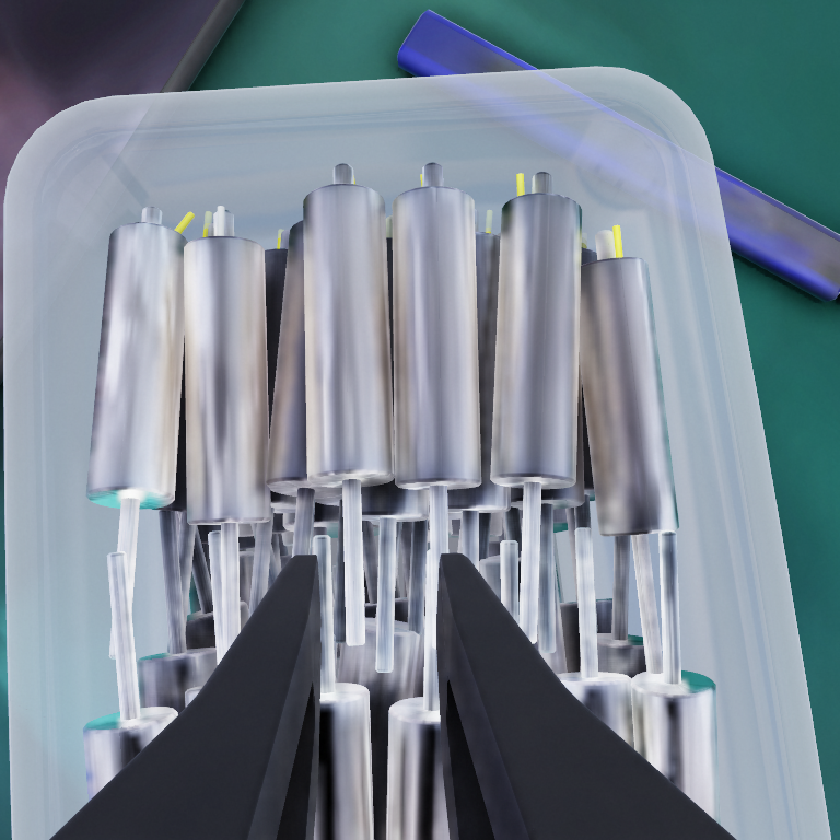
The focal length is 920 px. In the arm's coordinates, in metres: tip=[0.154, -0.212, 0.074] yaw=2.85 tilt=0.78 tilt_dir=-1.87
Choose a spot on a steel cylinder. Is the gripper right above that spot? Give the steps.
Steel cylinder: pixel (336, 272)
Spot straight below the gripper: (371, 593)
Error right in the image ≈ -0.006 m
Error up in the image ≈ 0.051 m
Image right, in the arm's axes = (cos(yaw), sin(yaw)) = (cos(2.85), sin(2.85)) = (-0.958, 0.287)
Image up, in the arm's axes = (-sin(yaw), cos(yaw)) = (-0.287, -0.958)
Move = error right * image right + error up * image up = -0.006 * (-0.958, 0.287) + 0.051 * (-0.287, -0.958) = (-0.009, -0.051) m
Target = tip + move = (0.154, -0.212) + (-0.009, -0.051) = (0.145, -0.263) m
Distance to move = sqrt((-0.009)^2 + (-0.051)^2) = 0.052 m
Lined up (within 0.02 m)? 0.052 >= 0.02, so no
